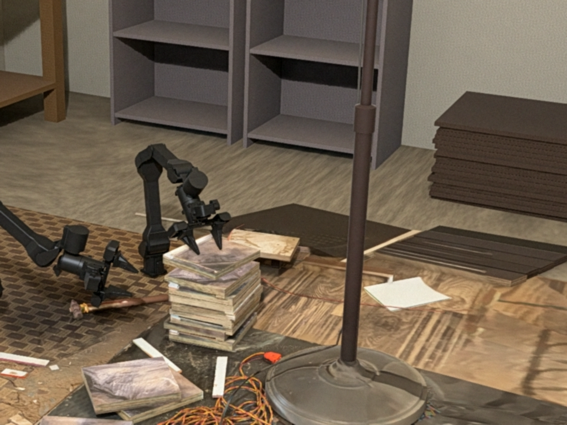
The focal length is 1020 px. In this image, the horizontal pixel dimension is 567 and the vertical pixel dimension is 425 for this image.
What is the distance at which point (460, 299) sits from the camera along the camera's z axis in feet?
10.570

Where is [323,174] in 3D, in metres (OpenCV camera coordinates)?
(0.166, -0.162, 4.289)

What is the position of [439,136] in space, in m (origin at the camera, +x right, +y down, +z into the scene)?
(0.607, -0.296, 3.978)

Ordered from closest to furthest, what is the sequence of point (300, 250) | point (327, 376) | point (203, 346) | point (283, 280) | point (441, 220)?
point (327, 376) → point (203, 346) → point (283, 280) → point (300, 250) → point (441, 220)

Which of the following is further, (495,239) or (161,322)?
(495,239)

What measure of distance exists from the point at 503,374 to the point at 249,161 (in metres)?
1.893

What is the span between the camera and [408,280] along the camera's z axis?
3328mm

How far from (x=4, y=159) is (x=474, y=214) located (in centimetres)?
194.1

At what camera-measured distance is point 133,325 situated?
2.955 meters

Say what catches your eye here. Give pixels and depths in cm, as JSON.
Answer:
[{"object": "white strip", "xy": [31, 359], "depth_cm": 272.9}, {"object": "white sheet", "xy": [415, 289], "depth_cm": 326.7}, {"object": "dark plank", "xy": [395, 255], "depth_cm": 345.6}]

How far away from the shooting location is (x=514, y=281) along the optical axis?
10.906 ft

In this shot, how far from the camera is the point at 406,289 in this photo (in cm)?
326.0

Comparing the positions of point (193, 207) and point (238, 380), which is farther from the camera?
point (193, 207)

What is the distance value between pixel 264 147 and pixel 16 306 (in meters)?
1.811

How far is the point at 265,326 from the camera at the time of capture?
298.4cm

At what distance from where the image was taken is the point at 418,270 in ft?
11.185

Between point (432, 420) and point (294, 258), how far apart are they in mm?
1057

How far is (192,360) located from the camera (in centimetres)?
274.8
